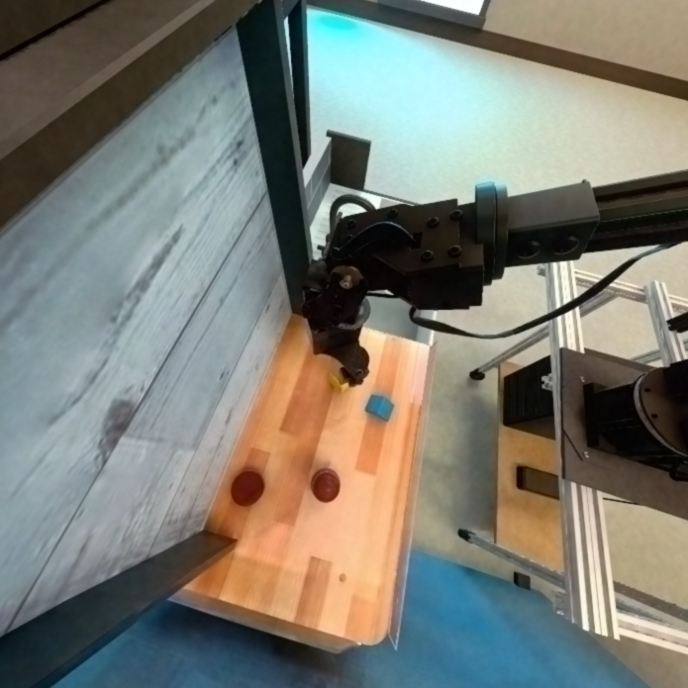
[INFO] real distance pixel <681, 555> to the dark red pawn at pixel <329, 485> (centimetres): 133.0
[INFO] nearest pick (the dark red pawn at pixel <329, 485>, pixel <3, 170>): pixel <3, 170>
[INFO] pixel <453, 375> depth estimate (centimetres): 102.8
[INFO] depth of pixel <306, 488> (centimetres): 35.9
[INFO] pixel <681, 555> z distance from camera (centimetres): 83.2
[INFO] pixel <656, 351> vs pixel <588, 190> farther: pixel <656, 351>
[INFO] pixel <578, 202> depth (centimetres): 11.2
